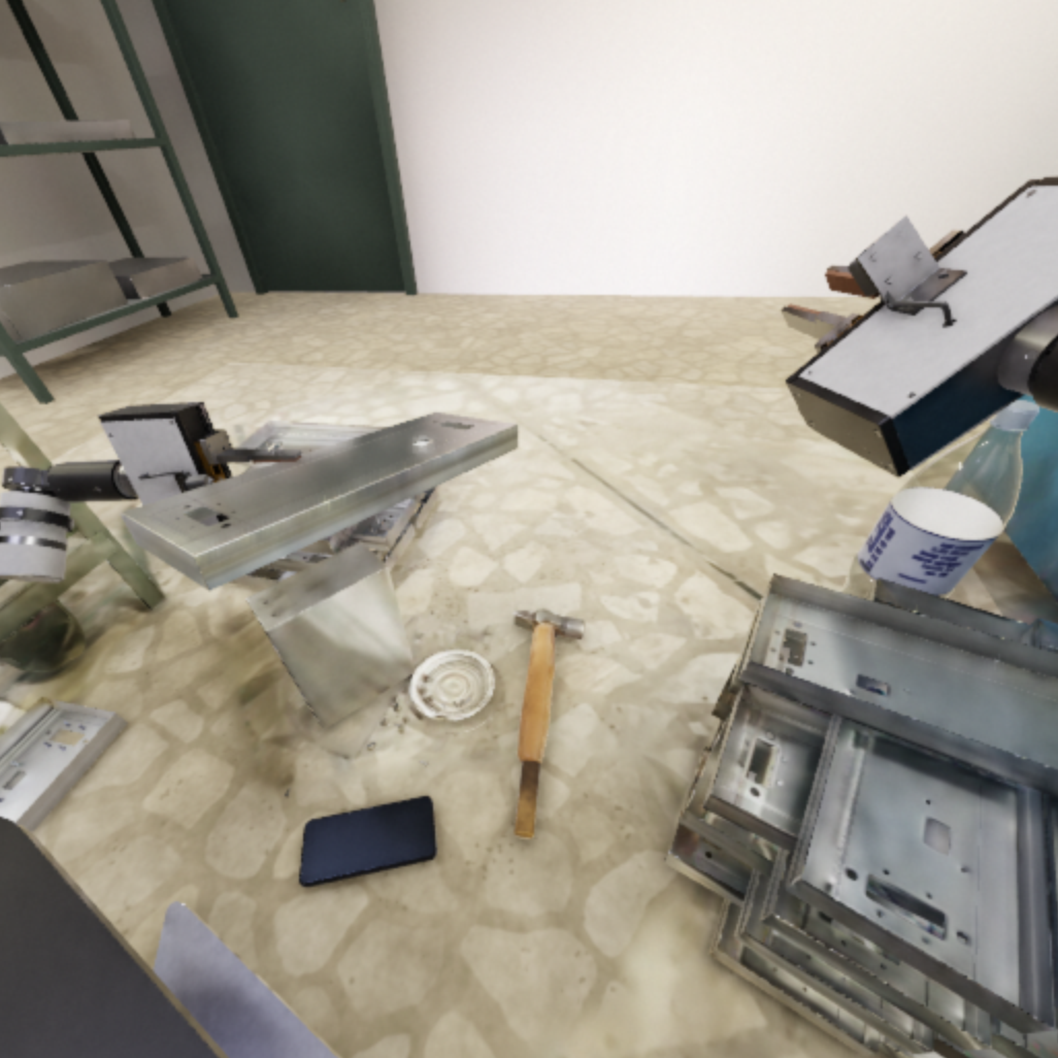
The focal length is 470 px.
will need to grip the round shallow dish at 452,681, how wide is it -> about 0.125 m
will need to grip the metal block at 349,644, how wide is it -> about 0.153 m
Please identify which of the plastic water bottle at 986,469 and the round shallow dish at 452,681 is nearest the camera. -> the plastic water bottle
